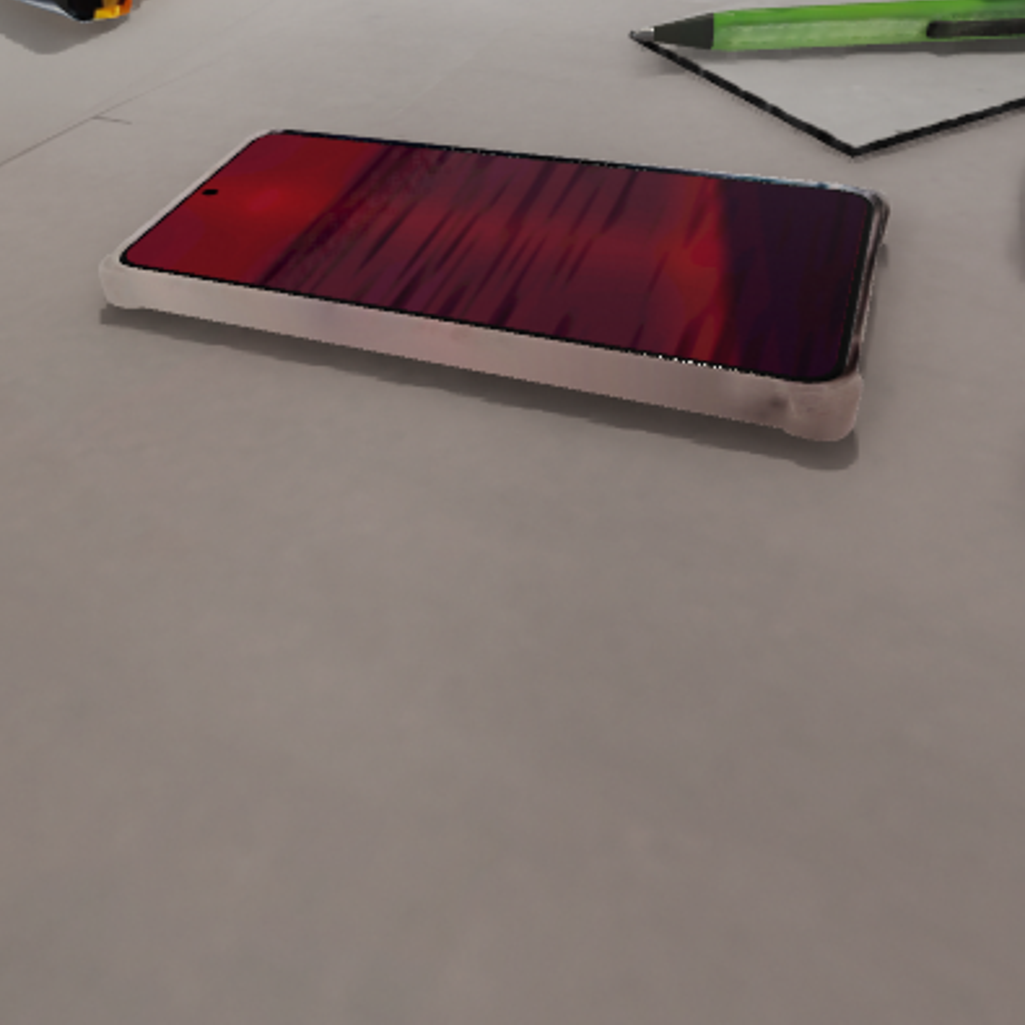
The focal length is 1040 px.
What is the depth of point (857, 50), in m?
0.321
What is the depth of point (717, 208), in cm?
24.0
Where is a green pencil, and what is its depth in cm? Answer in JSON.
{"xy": [1000, 22], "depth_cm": 30.6}
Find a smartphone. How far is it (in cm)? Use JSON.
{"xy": [769, 315], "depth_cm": 20.5}
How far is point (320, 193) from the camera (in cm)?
26.7
